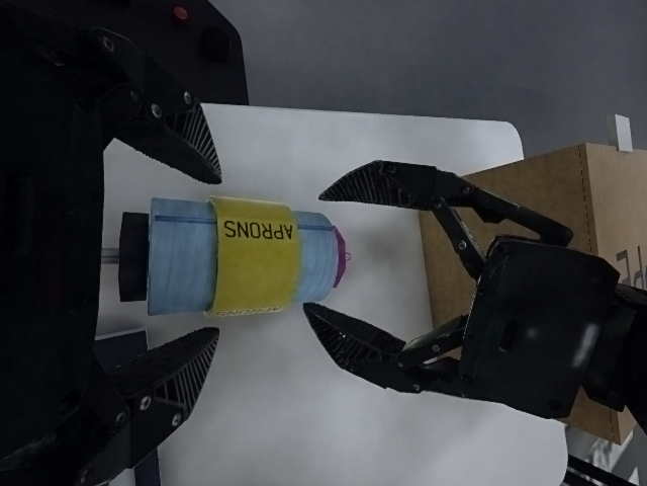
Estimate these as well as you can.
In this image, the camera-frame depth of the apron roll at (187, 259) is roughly 0.148 meters.
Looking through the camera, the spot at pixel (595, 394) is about 0.128 meters away.
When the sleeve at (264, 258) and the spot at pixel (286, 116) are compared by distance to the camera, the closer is the sleeve at (264, 258).
